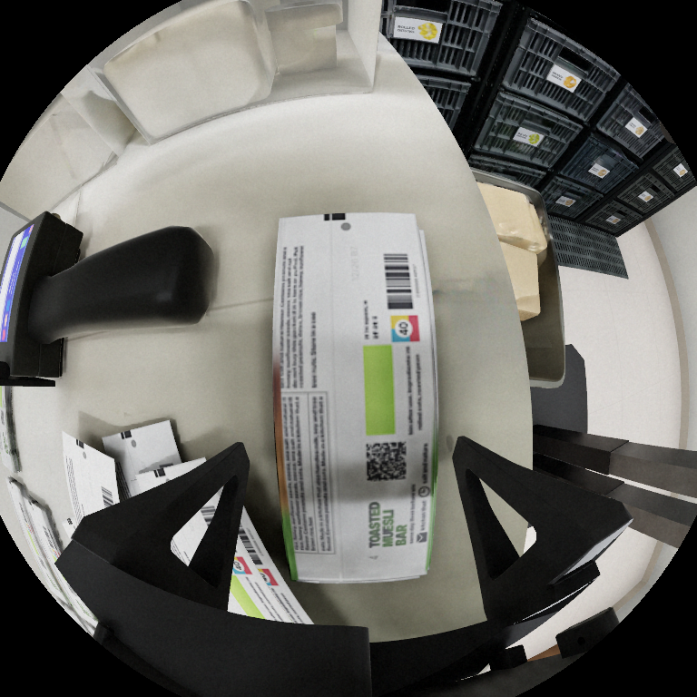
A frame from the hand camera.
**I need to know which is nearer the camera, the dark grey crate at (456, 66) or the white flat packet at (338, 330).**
The white flat packet

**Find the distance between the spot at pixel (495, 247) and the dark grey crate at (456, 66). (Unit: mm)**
734 millimetres

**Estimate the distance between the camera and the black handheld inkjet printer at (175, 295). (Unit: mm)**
109 millimetres

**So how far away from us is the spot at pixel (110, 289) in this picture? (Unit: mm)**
101 millimetres

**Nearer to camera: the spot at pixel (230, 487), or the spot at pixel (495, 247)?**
The spot at pixel (230, 487)

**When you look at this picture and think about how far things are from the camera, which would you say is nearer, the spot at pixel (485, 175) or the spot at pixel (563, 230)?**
The spot at pixel (485, 175)

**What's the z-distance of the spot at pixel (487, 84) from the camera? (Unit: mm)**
411 millimetres

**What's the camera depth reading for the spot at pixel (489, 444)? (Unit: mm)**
138 millimetres

